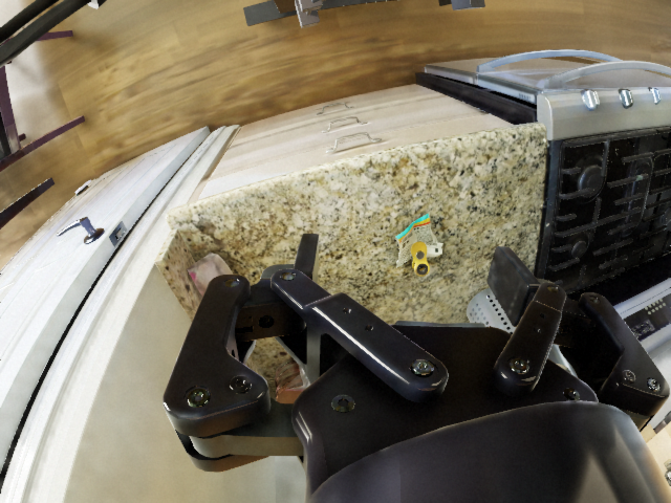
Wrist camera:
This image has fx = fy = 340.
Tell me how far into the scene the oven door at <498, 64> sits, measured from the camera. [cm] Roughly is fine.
Around 79 cm
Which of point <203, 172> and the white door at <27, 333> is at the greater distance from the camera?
Point <203, 172>
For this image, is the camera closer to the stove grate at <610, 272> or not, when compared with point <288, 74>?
Yes
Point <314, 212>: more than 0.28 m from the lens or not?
Yes
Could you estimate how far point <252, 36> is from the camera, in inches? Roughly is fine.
Around 45 in
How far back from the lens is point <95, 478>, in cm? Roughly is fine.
Around 25 cm
